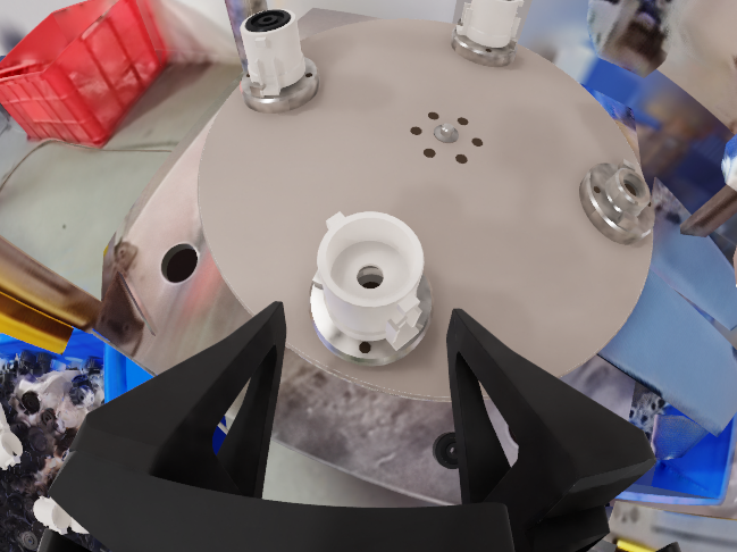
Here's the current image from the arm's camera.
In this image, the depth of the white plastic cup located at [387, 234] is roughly 13 cm.
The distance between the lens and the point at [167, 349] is 28 cm.
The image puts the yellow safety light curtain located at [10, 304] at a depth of 18 cm.
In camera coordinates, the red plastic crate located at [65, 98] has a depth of 91 cm.
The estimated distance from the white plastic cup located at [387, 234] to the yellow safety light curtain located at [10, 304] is 28 cm.
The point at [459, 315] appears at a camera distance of 11 cm.
